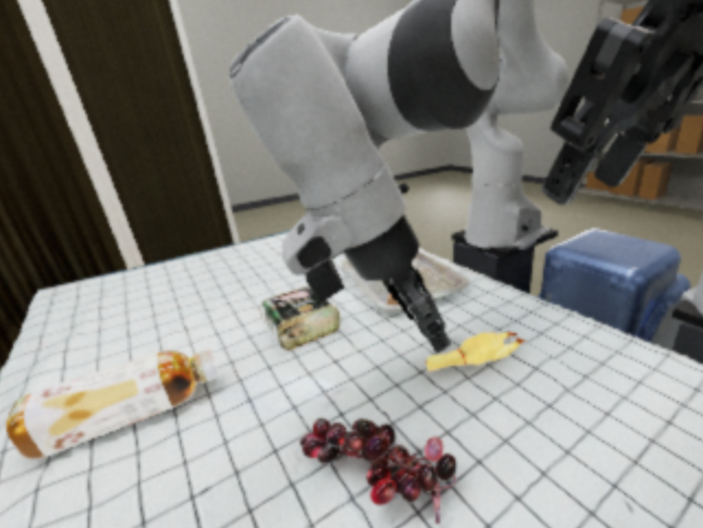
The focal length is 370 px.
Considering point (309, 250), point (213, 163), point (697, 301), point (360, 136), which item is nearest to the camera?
point (360, 136)

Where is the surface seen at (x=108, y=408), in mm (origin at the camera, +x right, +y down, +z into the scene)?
(-247, 155, 447)

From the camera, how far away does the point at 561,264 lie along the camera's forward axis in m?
0.690

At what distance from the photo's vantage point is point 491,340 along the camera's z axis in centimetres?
46.0

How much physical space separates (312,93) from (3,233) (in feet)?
2.817

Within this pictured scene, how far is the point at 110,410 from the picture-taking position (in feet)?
1.470

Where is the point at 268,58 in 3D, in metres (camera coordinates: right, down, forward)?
(-0.053, -0.146, 0.285)

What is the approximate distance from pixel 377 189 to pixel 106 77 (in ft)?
3.360

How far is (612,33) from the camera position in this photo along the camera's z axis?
0.530 feet

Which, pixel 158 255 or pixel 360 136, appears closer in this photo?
pixel 360 136

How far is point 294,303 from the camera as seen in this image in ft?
1.942

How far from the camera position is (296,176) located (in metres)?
0.332

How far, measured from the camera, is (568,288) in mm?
690

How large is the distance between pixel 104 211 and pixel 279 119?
966mm

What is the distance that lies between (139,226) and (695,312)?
1298mm

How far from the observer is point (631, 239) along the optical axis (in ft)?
2.283

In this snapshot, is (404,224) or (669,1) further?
(404,224)
